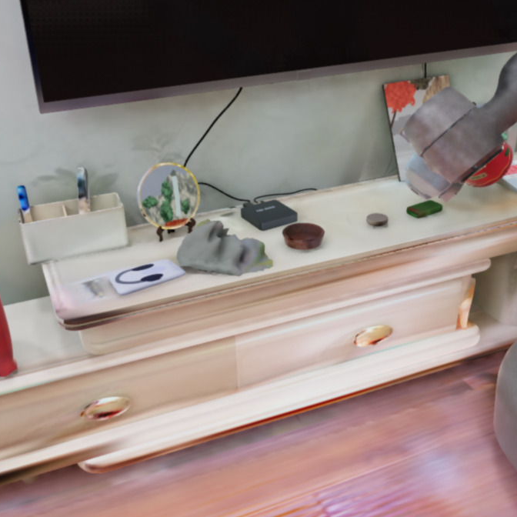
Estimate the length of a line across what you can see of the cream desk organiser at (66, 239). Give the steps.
Real size ≈ 21.3 cm
Opposite edges: (22, 237), (125, 219)
Size in the image = √((125 − 22)² + (237 − 219)²) = 105 px
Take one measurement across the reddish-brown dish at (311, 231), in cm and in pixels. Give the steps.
Real size ≈ 8.4 cm
Opposite edges: (283, 236), (323, 236)
Size in the image = 323 − 283 = 40 px
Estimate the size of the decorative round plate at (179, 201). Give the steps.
Real size ≈ 14.5 cm
Opposite edges: (168, 162), (168, 229)
Size in the image = 229 − 162 = 67 px
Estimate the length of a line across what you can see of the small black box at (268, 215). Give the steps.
Real size ≈ 13.1 cm
Opposite edges: (241, 217), (297, 213)
Size in the image = √((297 − 241)² + (217 − 213)²) = 56 px
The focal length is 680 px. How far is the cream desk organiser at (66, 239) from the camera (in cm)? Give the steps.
Depth = focal length × real size ÷ size in the image = 680 × 21.3 ÷ 105 = 137.9 cm
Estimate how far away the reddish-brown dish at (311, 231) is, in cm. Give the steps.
Depth = focal length × real size ÷ size in the image = 680 × 8.4 ÷ 40 = 142.8 cm
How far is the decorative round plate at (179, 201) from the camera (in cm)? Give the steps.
Depth = focal length × real size ÷ size in the image = 680 × 14.5 ÷ 67 = 147.2 cm
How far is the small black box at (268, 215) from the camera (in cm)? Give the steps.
Depth = focal length × real size ÷ size in the image = 680 × 13.1 ÷ 56 = 159.1 cm
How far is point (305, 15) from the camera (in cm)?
146.8
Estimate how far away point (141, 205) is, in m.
1.458
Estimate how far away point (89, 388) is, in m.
1.363
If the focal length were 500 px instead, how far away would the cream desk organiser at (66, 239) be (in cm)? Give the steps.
Depth = focal length × real size ÷ size in the image = 500 × 21.3 ÷ 105 = 101.4 cm
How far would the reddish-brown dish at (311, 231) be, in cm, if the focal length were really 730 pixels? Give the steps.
Depth = focal length × real size ÷ size in the image = 730 × 8.4 ÷ 40 = 153.3 cm
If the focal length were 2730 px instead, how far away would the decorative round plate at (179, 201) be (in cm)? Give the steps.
Depth = focal length × real size ÷ size in the image = 2730 × 14.5 ÷ 67 = 590.8 cm
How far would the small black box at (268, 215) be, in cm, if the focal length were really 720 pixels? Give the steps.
Depth = focal length × real size ÷ size in the image = 720 × 13.1 ÷ 56 = 168.4 cm
